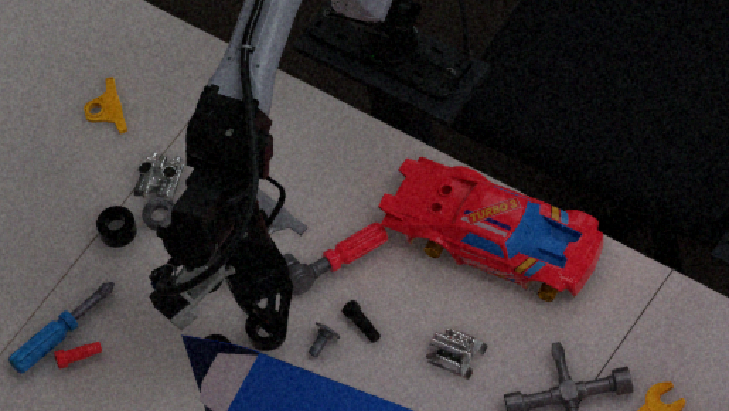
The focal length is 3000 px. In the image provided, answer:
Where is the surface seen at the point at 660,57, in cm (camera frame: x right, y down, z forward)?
(38.3, -19.2, 388.3)

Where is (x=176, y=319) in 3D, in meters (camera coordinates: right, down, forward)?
(-0.203, 0.123, 3.228)

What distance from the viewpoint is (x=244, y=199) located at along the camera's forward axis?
317.7cm

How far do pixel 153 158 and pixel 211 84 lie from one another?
41.1cm

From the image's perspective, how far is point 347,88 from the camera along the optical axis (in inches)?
176.71

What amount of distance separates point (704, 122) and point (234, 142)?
906 mm

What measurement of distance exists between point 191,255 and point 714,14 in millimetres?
1050

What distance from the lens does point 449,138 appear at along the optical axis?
4.421 meters

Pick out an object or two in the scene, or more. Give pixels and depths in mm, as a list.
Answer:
- blue screwdriver [68, 319]: 3420 mm
- silver engine block [453, 352]: 3349 mm
- grey cross wrench [515, 404]: 3296 mm
- red handled grey ratchet [330, 261]: 3419 mm

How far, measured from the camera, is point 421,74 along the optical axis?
140.28 inches

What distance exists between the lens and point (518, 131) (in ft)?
12.625

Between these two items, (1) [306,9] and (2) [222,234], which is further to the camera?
(1) [306,9]

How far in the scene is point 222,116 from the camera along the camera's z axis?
123.08 inches

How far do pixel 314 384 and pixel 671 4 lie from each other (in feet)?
3.638

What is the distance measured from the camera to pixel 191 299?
3218 millimetres

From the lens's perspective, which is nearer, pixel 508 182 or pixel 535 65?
pixel 535 65

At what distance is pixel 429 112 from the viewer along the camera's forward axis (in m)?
3.543

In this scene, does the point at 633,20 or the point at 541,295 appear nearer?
the point at 541,295
